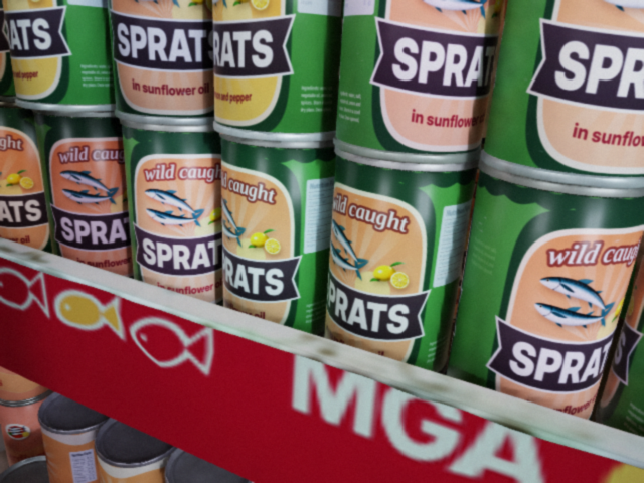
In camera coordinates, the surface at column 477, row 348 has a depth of 175 mm.
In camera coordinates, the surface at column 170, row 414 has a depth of 204 mm.
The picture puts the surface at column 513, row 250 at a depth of 157 mm.
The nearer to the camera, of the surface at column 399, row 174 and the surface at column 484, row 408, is the surface at column 484, row 408.
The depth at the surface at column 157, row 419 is 209 mm.
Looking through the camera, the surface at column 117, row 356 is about 209 mm away.
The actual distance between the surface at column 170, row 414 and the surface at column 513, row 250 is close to 143 mm.
